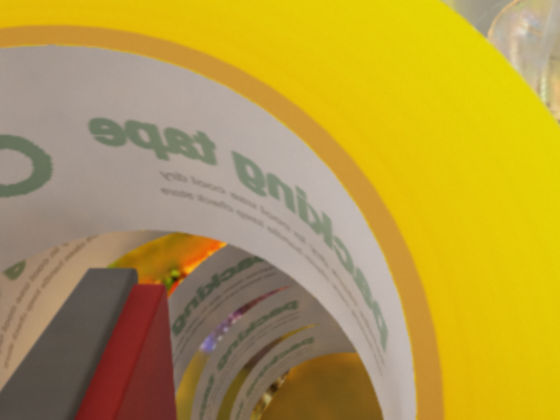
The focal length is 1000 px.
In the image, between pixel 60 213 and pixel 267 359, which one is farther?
pixel 267 359

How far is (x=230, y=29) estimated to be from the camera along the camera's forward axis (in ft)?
0.35

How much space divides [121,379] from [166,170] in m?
0.06

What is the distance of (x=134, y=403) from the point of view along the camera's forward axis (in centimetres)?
8.3

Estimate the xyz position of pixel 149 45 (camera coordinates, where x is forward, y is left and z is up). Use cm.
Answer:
(10.7, 1.4, 1.7)

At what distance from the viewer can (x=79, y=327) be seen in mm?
87

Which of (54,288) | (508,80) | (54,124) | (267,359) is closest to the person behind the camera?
(508,80)

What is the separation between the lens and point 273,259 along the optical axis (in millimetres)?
153

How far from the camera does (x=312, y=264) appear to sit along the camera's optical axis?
13.9 cm

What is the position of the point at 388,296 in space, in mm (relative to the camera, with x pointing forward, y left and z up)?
(102, -11, -9)

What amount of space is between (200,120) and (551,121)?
0.04m

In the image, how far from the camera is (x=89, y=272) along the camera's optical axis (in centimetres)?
9.7

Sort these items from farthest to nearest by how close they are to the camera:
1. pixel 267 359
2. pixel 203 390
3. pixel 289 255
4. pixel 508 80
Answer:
pixel 267 359 > pixel 203 390 > pixel 289 255 > pixel 508 80

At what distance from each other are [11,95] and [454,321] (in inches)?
2.26

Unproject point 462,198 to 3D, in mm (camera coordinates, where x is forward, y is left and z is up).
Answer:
(98, -18, 1)

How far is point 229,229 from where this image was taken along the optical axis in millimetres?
150

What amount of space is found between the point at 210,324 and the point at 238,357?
0.155 feet

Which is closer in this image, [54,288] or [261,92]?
[261,92]

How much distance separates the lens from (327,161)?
100 mm

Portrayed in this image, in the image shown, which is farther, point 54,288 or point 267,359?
point 267,359

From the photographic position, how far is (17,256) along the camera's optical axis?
15.7 centimetres

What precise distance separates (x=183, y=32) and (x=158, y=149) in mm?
25

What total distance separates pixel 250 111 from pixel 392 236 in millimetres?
21
